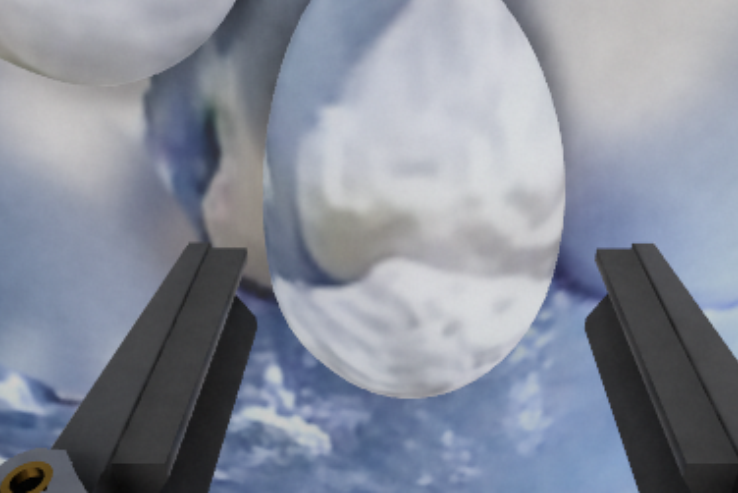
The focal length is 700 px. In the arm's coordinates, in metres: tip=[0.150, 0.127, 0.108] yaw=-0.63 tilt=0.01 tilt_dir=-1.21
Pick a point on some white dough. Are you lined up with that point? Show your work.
White dough: pixel (399, 169)
Spot straight below the gripper: (420, 239)
Gap right in the picture ≈ -0.005 m
Gap up in the picture ≈ 0.019 m
Picture right, in the arm's axes = (cos(yaw), sin(yaw)) = (cos(-0.63), sin(-0.63)) = (0.808, -0.589)
Picture up, in the arm's axes = (-sin(yaw), cos(yaw)) = (0.589, 0.808)
Move = gap right × picture right + gap up × picture up = -0.005 × (0.808, -0.589) + 0.019 × (0.589, 0.808) = (0.007, 0.018) m
Target = tip + move = (0.150, 0.127) + (0.007, 0.018) = (0.157, 0.145) m
Length of the move = √(0.007² + 0.018²) = 0.019 m
Lined up (within 0.02 m)? 0.019 < 0.02, so yes
